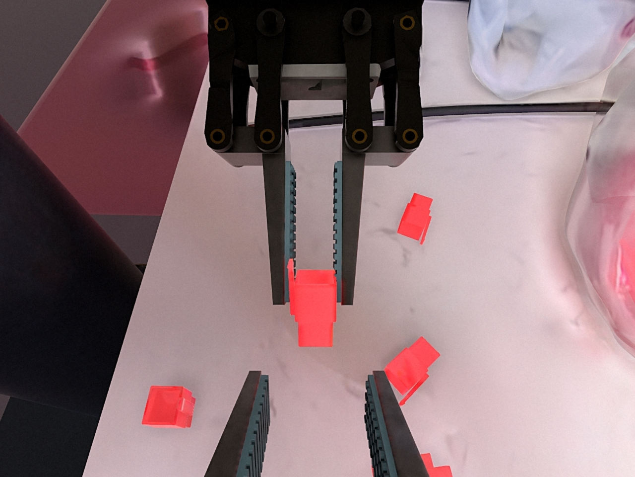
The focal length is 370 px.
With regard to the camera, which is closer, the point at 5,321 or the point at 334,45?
the point at 334,45

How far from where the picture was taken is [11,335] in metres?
0.238

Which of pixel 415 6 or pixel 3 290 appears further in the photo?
pixel 3 290

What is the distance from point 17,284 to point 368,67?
23.8cm

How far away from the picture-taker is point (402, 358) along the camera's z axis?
20.5cm

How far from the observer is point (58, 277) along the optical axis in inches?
9.83

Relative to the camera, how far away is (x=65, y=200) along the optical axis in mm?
262

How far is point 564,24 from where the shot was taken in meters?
0.345

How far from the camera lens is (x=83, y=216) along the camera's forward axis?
0.284 m

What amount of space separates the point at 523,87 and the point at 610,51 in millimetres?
90

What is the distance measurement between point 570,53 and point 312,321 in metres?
0.367

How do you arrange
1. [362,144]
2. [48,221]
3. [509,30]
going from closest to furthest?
[362,144] < [48,221] < [509,30]

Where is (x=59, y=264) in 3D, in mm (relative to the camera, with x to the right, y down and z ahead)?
(-175, 18, 248)

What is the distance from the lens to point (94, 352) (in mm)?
310

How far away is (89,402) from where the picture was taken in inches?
14.27

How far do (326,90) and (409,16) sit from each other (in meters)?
0.044

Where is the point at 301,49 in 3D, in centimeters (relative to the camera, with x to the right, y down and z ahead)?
(-0.7, -7.9, 15.2)

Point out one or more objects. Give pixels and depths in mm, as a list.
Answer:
- single black cable (545, 108): 334 mm
- loose red housing (419, 214): 258 mm
